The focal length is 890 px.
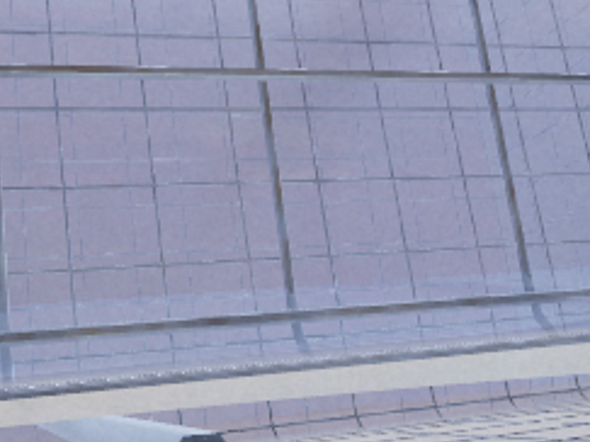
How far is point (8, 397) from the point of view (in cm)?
4.1

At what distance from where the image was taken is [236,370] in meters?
0.045

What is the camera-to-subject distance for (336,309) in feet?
0.364

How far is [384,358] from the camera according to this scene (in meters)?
0.048

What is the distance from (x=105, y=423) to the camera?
27 millimetres

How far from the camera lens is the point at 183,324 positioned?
104 mm
